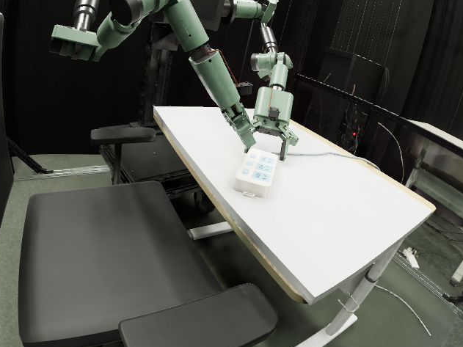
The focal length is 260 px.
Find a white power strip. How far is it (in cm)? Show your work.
Location: (258, 172)
Edges: (238, 169), (272, 178)
Apparent size = √((272 - 238)² + (178 - 169)²) = 35 px
True size ≈ 6.9 cm
Depth = focal length · true size / apparent size = 260 · 6.9 / 35 = 51.3 cm
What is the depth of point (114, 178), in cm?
79.3
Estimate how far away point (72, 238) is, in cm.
47.1
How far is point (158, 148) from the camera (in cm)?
115.3
